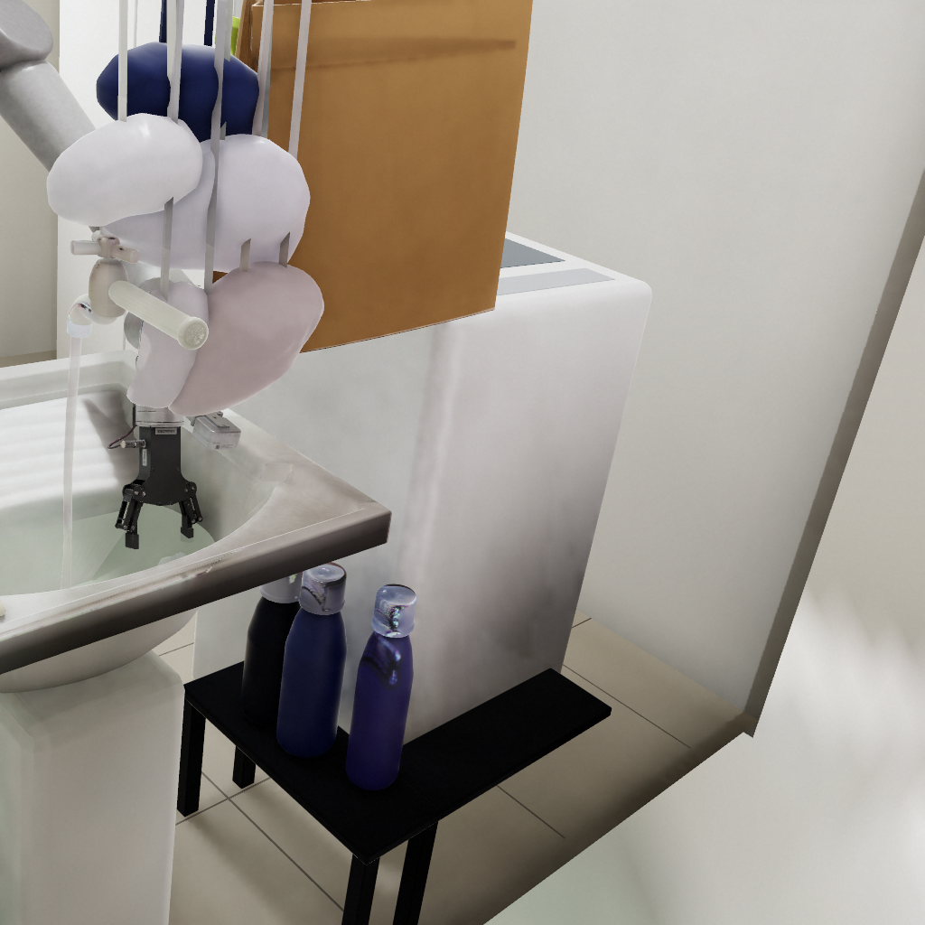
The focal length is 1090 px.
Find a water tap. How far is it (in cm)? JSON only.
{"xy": [100, 298], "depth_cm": 103.0}
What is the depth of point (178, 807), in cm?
193.6
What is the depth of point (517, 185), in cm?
265.3
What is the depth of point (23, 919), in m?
1.277
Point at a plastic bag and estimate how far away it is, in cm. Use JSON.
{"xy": [182, 300], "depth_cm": 103.6}
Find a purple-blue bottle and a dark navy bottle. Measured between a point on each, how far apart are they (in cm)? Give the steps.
Purple-blue bottle: pixel (387, 674), depth: about 158.3 cm
Dark navy bottle: pixel (304, 671), depth: about 164.2 cm
Difference in the image plane: about 12.8 cm
Depth difference = 164.2 - 158.3 = 5.9 cm
Straight-line distance = sqrt(difference in the image plane^2 + depth difference^2) = sqrt(12.8^2 + 5.9^2) = 14.1 cm
